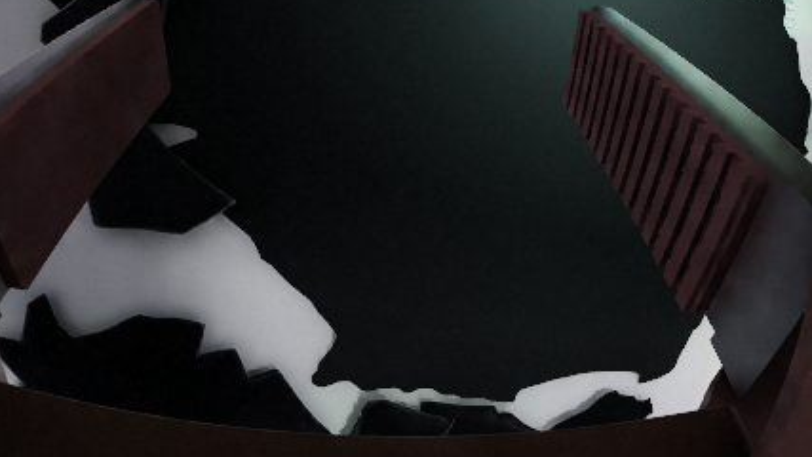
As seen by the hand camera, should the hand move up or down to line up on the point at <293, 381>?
down
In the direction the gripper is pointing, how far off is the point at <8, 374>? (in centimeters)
3.9 centimeters
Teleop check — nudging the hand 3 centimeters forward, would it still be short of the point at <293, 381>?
yes
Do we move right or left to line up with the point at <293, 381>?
left
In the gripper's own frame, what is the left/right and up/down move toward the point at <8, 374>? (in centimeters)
23.0 centimeters to the left / 21.2 centimeters down
